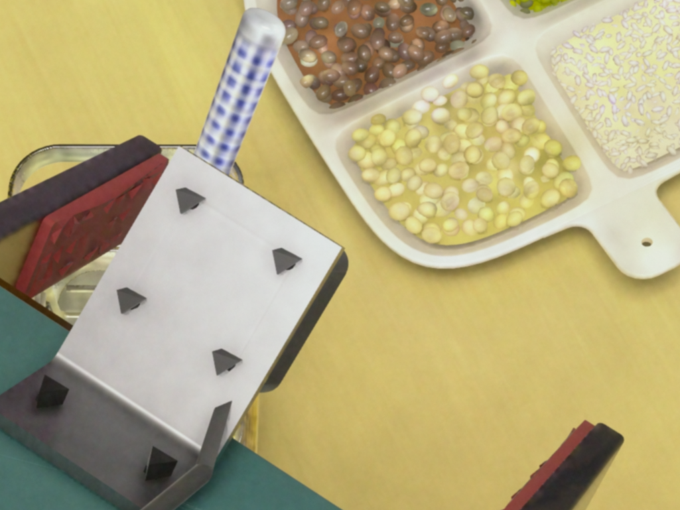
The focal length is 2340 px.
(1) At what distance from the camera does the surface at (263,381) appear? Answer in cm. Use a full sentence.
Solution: From the look of it, the surface at (263,381) is 32 centimeters from the camera.
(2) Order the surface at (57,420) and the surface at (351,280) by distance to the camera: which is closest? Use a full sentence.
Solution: Checking the surface at (57,420) against the surface at (351,280), the one with less depth is the surface at (57,420).
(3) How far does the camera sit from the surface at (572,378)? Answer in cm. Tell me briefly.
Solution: The surface at (572,378) sits 80 centimeters from the camera.
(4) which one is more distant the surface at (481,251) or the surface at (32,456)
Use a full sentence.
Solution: Of the two, the surface at (481,251) and the surface at (32,456), the farther is the surface at (481,251).
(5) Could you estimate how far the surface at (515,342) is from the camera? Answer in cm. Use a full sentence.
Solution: The surface at (515,342) lies at roughly 81 centimeters from the camera.
